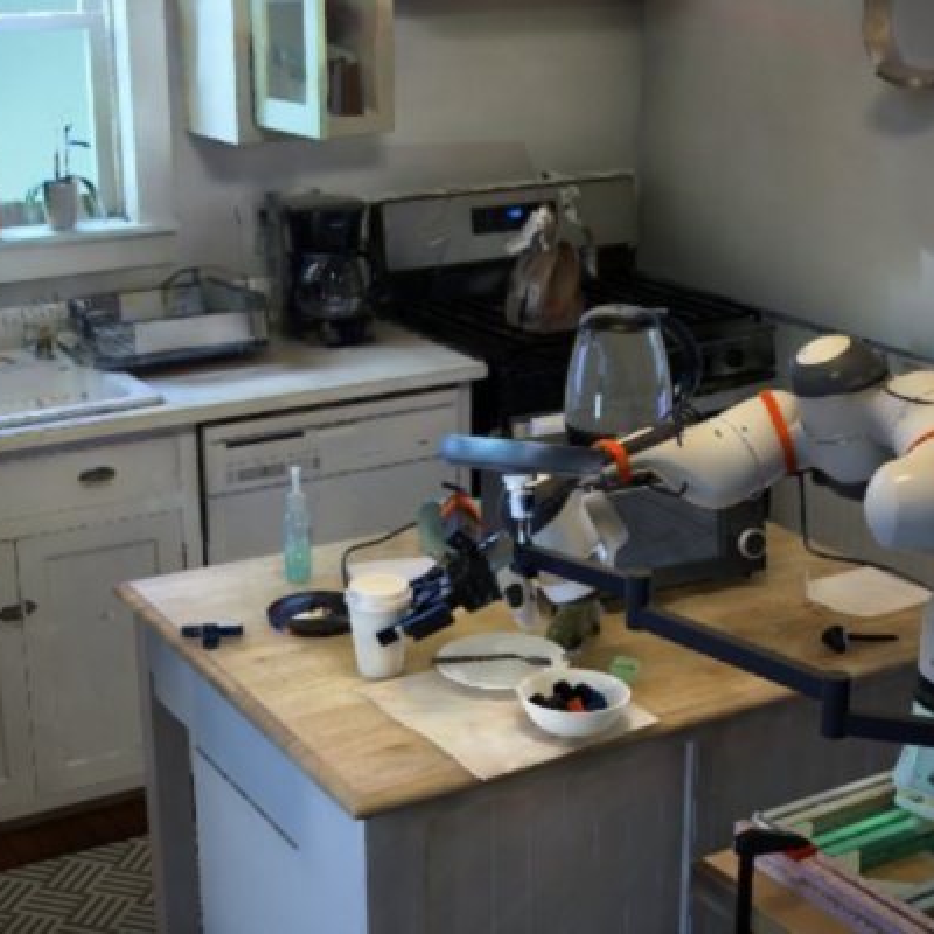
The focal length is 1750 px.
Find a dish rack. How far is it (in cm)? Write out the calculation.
Position in the image: (103, 351)
Edge pixels: (58, 339), (246, 319)
Size in pixels = sqrt((246 - 58)^2 + (339 - 319)^2) = 189 px
Real size ≈ 44.2 cm
Distance = focal length * real size / size in pixels = 1750 * 44.2 / 189 = 409.3 cm
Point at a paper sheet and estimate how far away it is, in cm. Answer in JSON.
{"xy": [874, 594], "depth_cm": 254.5}
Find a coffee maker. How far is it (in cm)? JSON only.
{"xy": [325, 225], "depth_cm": 396.9}
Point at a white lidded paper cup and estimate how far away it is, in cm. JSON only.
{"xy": [372, 654], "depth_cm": 229.0}
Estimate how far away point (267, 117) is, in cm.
375.0
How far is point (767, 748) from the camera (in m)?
2.317
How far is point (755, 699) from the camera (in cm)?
223.5
